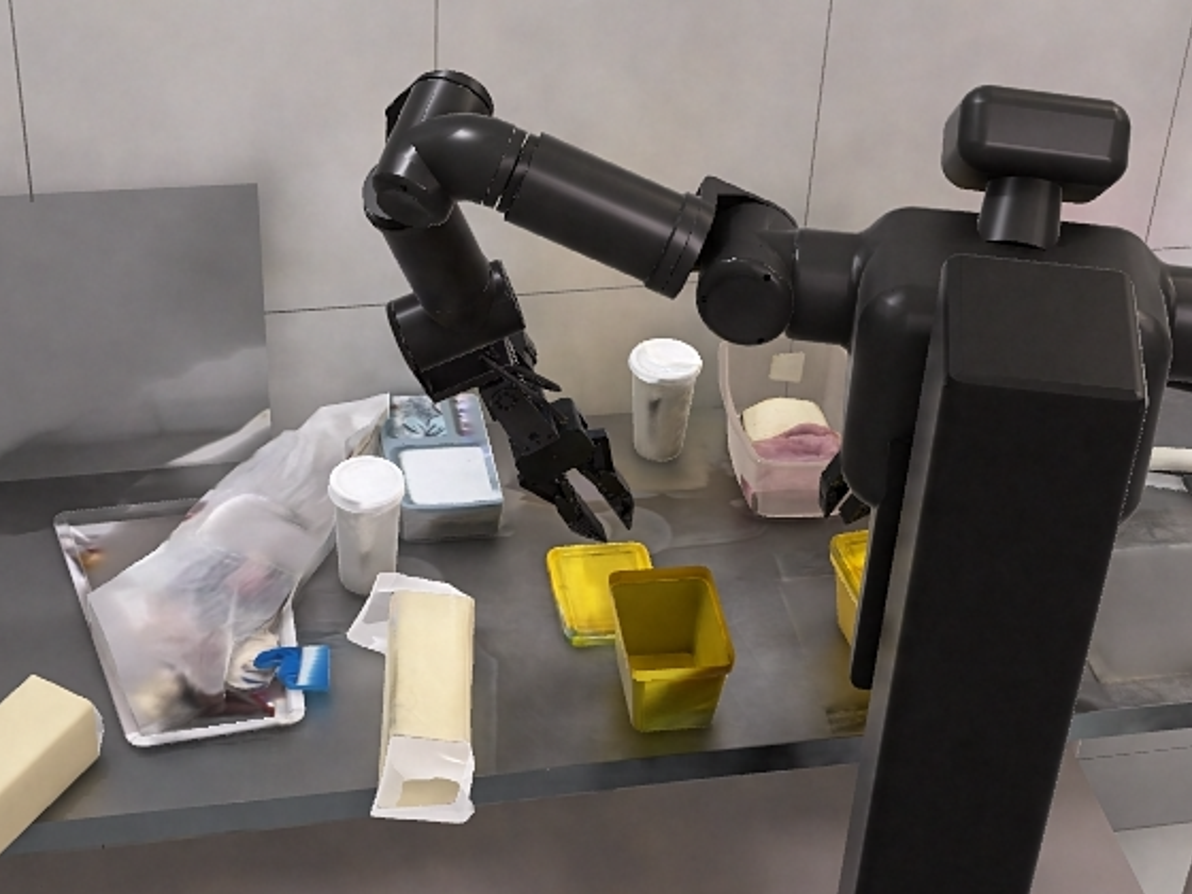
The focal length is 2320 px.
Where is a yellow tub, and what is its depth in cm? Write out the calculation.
Pixel: (669, 650)
Edges: (665, 568), (684, 727)
Apparent span = sqrt((684 - 665)^2 + (727 - 568)^2) = 160 px
True span ≈ 17.2 cm
Depth = focal length * true span / apparent span = 2320 * 17.2 / 160 = 249.4 cm
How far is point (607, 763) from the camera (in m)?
2.381
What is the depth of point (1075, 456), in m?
1.706
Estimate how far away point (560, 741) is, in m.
2.401
